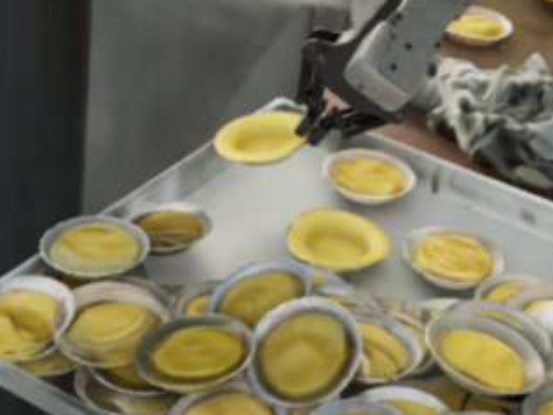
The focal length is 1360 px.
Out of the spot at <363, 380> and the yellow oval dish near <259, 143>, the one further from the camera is the yellow oval dish near <259, 143>.
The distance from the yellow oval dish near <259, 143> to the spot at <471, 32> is 378 mm.
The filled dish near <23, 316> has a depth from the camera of 876 mm.
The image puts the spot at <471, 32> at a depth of 1348 mm.
